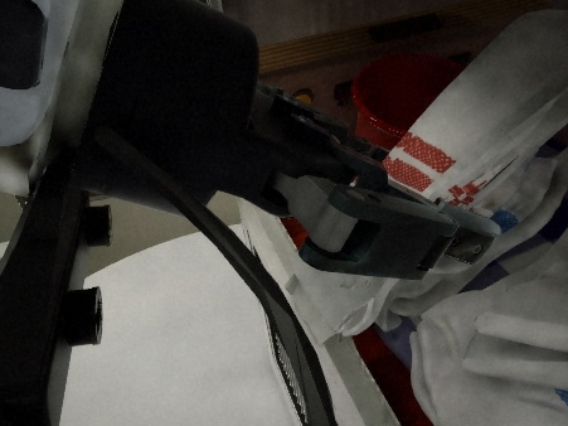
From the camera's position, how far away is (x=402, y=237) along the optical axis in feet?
0.478

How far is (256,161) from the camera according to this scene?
0.481 feet

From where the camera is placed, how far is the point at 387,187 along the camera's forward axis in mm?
172

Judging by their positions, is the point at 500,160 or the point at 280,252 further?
the point at 280,252

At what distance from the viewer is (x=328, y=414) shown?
0.278ft

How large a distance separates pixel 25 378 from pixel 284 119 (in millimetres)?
125

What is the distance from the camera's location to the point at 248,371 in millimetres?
614

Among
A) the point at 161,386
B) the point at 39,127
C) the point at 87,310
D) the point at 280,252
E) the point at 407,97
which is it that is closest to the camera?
the point at 39,127

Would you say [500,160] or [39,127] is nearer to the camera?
[39,127]

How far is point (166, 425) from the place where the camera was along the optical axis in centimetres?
56.5

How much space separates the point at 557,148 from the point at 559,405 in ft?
0.950

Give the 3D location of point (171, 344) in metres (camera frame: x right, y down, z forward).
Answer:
(-0.163, 0.191, 0.667)

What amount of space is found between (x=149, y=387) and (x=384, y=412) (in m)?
0.478

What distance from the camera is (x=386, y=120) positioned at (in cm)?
37.2

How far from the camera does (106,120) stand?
0.128m

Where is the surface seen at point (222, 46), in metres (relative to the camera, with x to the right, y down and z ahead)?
(-0.019, -0.051, 0.141)

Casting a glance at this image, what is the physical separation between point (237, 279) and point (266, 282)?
0.676 metres
